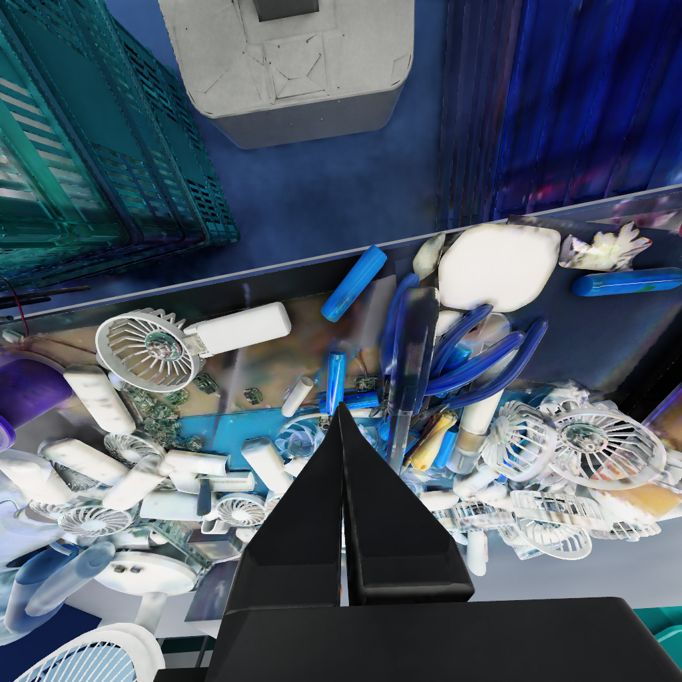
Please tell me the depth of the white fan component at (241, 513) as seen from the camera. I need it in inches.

The white fan component at (241, 513) sits about 9.6 in away.

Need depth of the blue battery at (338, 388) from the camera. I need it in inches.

Around 6.3 in.

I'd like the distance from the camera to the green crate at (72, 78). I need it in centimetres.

The camera is 34.4 cm from the green crate at (72, 78).

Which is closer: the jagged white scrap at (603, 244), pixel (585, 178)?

Should be the jagged white scrap at (603, 244).

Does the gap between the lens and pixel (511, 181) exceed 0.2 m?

yes

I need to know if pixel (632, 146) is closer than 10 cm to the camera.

no

